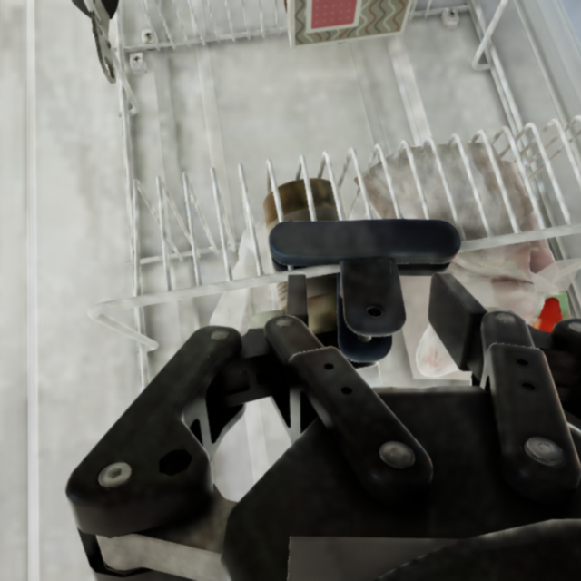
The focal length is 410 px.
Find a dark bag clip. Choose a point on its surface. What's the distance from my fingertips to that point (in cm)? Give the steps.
Where the fingertips would meet: pixel (366, 293), depth ≈ 17.0 cm
Dark bag clip: pixel (363, 247), depth ≈ 17.9 cm
Forward = object depth - fingertip depth = 17.9 - 17.0 = 0.9 cm
Right of the fingertips ≈ 0.0 cm
Down from the fingertips ≈ -2.0 cm
Straight-line distance = √(forward² + right² + down²) = √(0.9² + 0.0² + (-2.0)²) = 2.2 cm
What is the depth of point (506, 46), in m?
0.37
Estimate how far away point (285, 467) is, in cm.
7.6
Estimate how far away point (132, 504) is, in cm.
6.8
